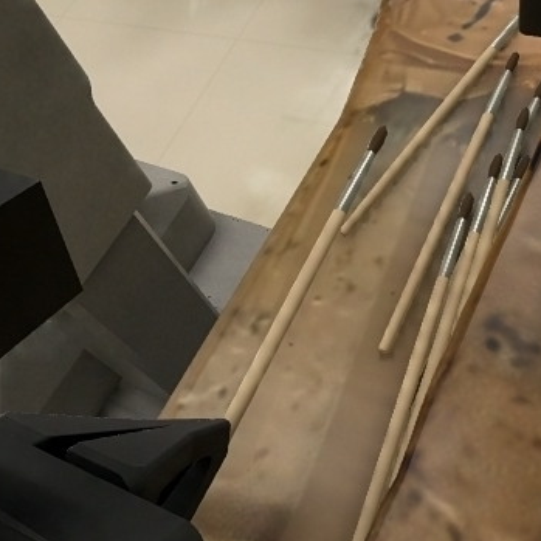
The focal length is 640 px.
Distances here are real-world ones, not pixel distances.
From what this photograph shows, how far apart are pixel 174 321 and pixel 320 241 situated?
1.740 feet

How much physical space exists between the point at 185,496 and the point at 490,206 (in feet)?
0.65

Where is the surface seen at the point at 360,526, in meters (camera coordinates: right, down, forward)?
(0.036, 0.102, 0.249)

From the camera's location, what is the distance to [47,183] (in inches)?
21.52

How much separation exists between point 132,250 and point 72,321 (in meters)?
0.10

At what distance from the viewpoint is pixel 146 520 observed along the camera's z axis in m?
0.14

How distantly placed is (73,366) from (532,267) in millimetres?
761

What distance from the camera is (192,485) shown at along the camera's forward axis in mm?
210

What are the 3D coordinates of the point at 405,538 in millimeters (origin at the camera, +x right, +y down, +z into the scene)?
(39, 77, 177)

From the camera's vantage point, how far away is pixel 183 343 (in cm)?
80.4

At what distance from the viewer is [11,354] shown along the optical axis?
82.4 centimetres

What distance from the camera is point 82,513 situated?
145 millimetres

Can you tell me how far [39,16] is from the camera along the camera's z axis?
19.61 inches

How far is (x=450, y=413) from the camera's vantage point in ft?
0.63

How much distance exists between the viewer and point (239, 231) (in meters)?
1.04

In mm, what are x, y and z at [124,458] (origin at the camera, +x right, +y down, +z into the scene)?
(-34, 45, 158)
